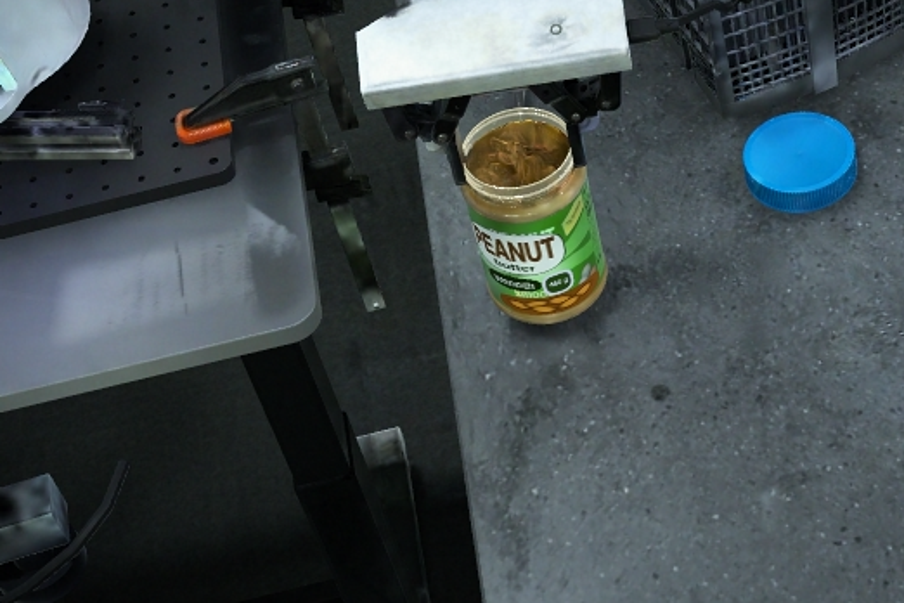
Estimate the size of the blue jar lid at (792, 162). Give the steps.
Physical size ≈ 7.2 cm
Opposite edges: (743, 162), (857, 162)
Apparent size = 857 - 743 = 114 px
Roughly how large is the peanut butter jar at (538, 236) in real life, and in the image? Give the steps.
Physical size ≈ 13.4 cm
Opposite edges: (505, 111), (562, 321)
Apparent size = √((562 - 505)² + (321 - 111)²) = 218 px
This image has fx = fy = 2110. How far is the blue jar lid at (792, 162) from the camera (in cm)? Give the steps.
Distance = focal length × physical size / apparent size = 2110 × 7.2 / 114 = 133.3 cm
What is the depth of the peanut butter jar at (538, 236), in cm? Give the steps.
Distance = focal length × physical size / apparent size = 2110 × 13.4 / 218 = 129.7 cm
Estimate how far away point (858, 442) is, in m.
1.221
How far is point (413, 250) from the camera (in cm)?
270.9
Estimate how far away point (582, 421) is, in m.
1.265
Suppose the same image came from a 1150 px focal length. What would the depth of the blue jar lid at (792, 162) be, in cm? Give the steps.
Distance = focal length × physical size / apparent size = 1150 × 7.2 / 114 = 72.6 cm
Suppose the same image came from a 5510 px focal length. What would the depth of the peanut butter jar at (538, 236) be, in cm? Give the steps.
Distance = focal length × physical size / apparent size = 5510 × 13.4 / 218 = 338.7 cm
